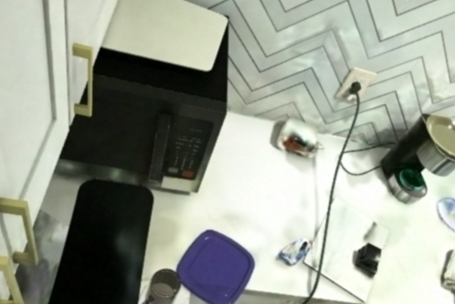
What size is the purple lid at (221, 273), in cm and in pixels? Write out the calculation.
Actual size ≈ 17.6 cm
Edges: (187, 250), (244, 288)
Size in the image = √((244 - 187)² + (288 - 250)²) = 69 px
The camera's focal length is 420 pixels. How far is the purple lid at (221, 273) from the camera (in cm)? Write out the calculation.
Depth = focal length · actual size / size in the image = 420 · 17.6 / 69 = 107.1 cm
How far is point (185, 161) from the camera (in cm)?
105.1
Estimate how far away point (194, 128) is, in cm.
95.9
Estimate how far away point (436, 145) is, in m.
1.26
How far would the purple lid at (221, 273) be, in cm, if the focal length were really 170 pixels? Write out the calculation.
Depth = focal length · actual size / size in the image = 170 · 17.6 / 69 = 43.4 cm
